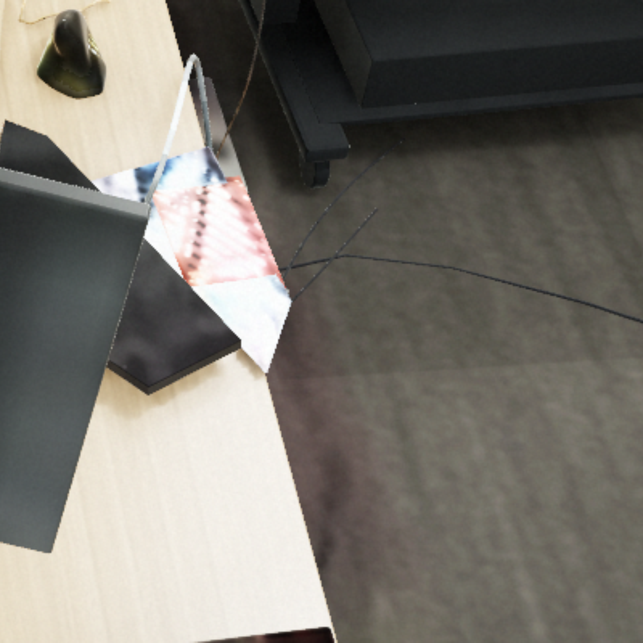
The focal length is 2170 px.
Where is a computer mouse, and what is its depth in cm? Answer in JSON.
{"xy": [71, 32], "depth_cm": 221.0}
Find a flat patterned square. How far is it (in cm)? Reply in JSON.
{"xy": [204, 245], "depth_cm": 210.3}
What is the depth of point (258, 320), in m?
2.050
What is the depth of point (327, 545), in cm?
280.7
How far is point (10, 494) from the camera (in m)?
1.613
